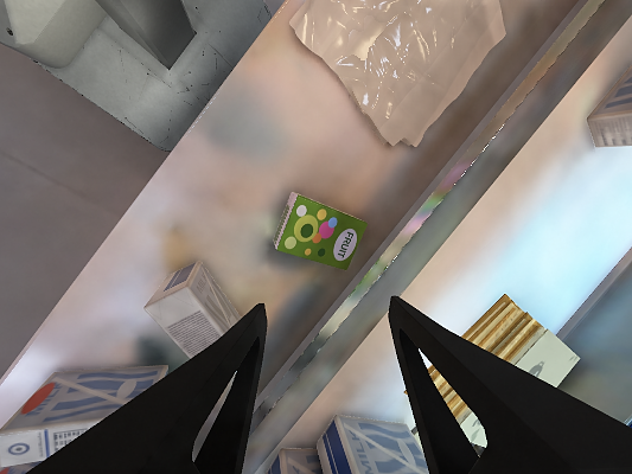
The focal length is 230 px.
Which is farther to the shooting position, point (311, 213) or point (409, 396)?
point (311, 213)

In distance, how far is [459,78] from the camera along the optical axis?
0.272m

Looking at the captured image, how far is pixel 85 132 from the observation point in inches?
31.65

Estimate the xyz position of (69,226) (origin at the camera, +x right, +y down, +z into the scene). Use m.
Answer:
(-0.888, -0.036, 0.869)

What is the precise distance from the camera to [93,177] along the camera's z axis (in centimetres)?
84.4

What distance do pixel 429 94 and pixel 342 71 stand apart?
0.113 metres

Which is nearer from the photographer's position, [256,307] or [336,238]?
[256,307]

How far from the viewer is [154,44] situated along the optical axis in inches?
20.00

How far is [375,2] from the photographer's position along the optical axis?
22.7cm

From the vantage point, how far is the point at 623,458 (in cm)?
3.2

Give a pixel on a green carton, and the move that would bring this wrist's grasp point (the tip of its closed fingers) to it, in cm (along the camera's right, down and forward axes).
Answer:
(321,222), offset (0.2, -5.2, 13.8)

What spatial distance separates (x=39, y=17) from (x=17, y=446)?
0.708 meters

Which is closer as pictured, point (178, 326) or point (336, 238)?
point (178, 326)

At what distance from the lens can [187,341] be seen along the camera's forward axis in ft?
0.715

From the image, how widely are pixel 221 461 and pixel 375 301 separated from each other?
0.144m

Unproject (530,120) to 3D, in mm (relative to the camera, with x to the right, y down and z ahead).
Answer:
(181, -97, 180)

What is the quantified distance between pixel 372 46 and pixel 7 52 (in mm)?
1121

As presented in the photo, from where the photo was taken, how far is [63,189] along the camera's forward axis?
83.3cm
